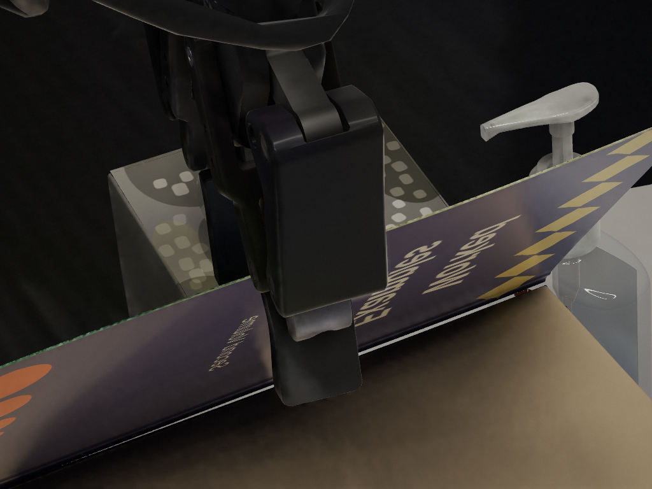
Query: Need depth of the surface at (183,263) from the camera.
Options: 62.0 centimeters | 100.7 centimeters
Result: 100.7 centimeters
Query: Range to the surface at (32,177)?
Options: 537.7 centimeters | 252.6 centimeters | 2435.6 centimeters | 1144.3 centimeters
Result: 252.6 centimeters
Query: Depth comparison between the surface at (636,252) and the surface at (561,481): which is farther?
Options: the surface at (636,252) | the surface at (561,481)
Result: the surface at (636,252)
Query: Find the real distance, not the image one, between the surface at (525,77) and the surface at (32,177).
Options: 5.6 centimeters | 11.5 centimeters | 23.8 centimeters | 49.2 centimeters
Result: 49.2 centimeters
